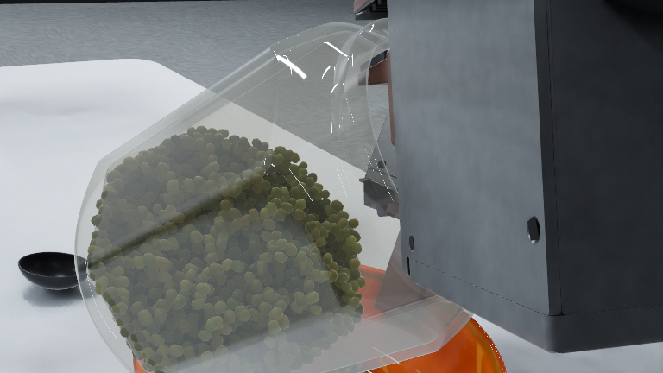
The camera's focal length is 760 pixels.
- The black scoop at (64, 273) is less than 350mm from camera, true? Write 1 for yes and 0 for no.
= 0
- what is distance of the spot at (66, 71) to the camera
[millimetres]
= 1090
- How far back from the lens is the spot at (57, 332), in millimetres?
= 509
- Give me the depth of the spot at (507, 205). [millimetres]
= 128
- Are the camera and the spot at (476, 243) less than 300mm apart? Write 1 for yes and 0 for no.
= 1
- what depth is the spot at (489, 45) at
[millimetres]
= 131
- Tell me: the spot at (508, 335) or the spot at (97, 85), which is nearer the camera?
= spot at (508, 335)
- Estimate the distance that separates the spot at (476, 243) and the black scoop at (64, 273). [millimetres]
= 488
